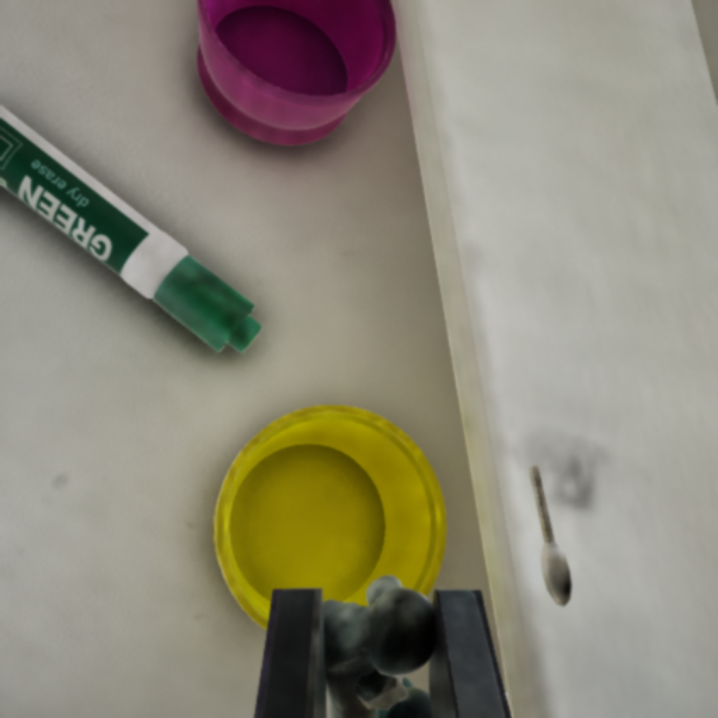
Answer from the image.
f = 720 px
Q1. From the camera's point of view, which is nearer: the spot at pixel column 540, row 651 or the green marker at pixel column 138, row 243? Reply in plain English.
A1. The spot at pixel column 540, row 651 is closer to the camera.

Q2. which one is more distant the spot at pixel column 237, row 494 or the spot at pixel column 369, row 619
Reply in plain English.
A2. The spot at pixel column 237, row 494 is further away.

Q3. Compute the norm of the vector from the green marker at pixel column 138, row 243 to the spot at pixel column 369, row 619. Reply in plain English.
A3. About 12.6 centimeters apart.

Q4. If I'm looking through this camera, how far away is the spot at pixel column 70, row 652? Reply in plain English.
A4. Depth: 18.6 centimeters.

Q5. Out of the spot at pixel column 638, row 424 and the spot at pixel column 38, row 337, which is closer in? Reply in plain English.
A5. The closer one is the spot at pixel column 638, row 424.

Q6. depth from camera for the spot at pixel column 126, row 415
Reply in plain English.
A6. Looks like 20.4 centimeters.

